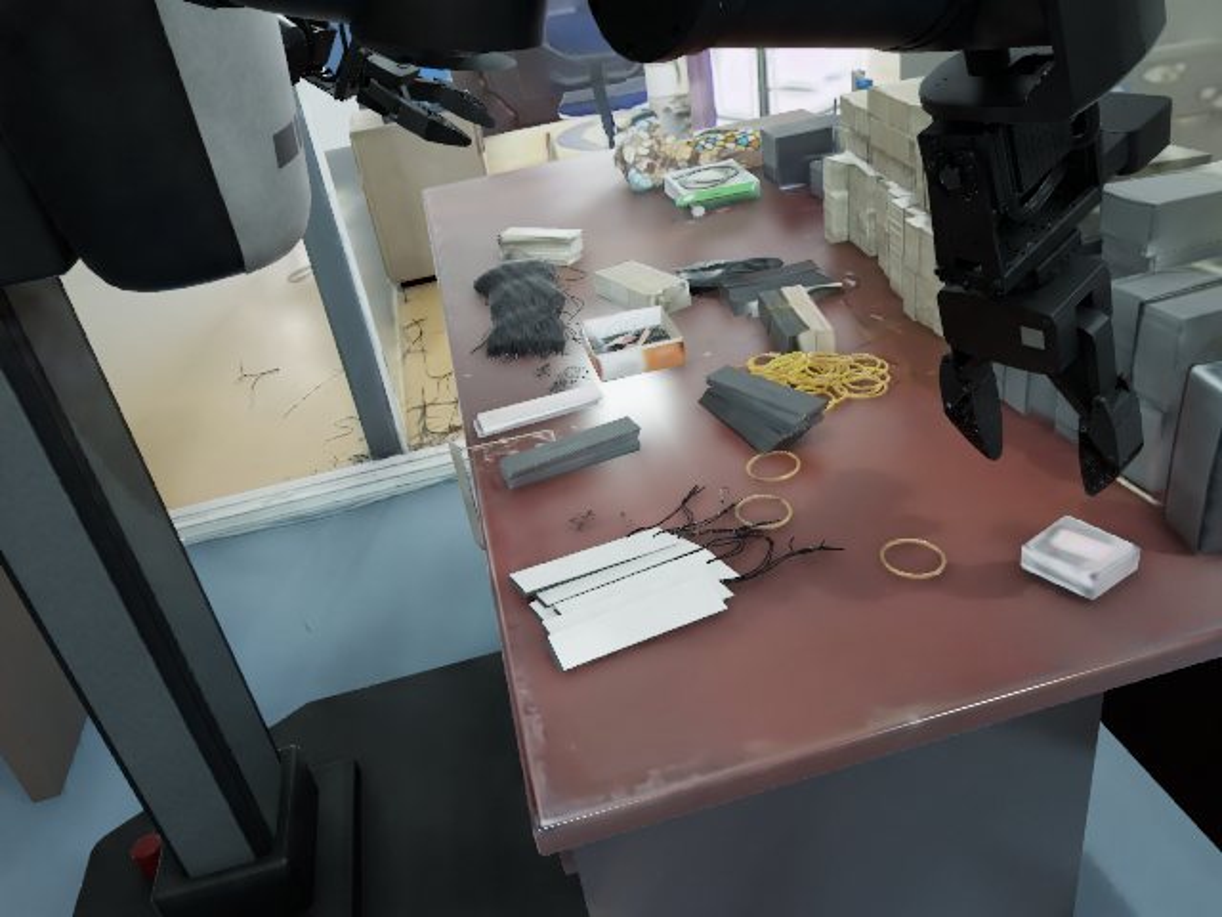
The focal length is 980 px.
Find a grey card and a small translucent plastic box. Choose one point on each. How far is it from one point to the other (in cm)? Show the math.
Grey card: pixel (520, 461), depth: about 89.6 cm
Small translucent plastic box: pixel (1119, 575), depth: about 66.2 cm
Difference in the image plane: about 43.3 cm
Depth difference = 89.6 - 66.2 = 23.4 cm
Total distance = sqrt(difference in the image plane^2 + depth difference^2) = sqrt(43.3^2 + 23.4^2) = 49.2 cm
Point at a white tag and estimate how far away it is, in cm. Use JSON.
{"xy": [692, 558], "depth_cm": 75.4}
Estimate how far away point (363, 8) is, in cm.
35.3
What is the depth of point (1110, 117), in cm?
57.5
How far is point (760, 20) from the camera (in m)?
0.38
